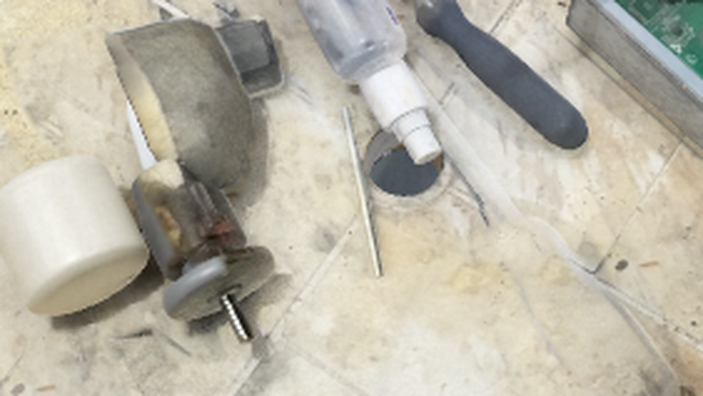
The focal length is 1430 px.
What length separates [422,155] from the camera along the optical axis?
72.5 centimetres

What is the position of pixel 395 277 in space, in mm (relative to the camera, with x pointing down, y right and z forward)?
(41, 22, 731)

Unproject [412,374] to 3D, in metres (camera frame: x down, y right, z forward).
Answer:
(0.088, 0.030, 0.713)

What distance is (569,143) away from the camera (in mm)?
737

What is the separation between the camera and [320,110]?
2.502 ft

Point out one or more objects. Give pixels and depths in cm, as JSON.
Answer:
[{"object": "grey handled screwdriver", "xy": [529, 93], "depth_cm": 73.9}, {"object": "clear spray bottle", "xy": [355, 28], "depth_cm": 73.1}, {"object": "grey mechanical component", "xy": [195, 130], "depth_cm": 70.5}]

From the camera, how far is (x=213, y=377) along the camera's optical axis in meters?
0.715

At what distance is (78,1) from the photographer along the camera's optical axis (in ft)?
2.570

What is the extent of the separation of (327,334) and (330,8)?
0.168 m

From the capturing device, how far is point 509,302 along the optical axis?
2.380 ft

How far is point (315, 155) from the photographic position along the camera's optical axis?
0.754 meters

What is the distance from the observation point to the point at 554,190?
74.5 cm
